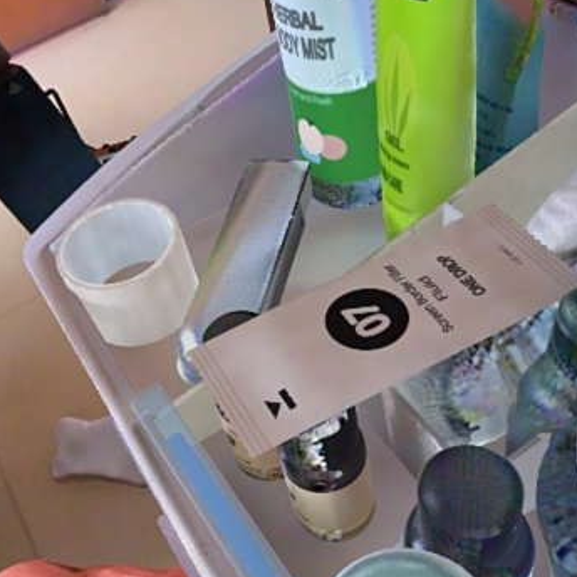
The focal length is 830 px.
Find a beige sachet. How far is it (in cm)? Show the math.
Pixel: (415, 314)
Edges: (219, 405), (539, 241)
Size in pixels = √((539 - 219)² + (405 - 241)²) = 360 px
Actual size ≈ 9.5 cm
Distance = focal length · actual size / size in pixels = 830 · 9.5 / 360 = 21.9 cm
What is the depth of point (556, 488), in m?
0.18
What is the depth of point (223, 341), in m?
0.22
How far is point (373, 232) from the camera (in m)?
0.31
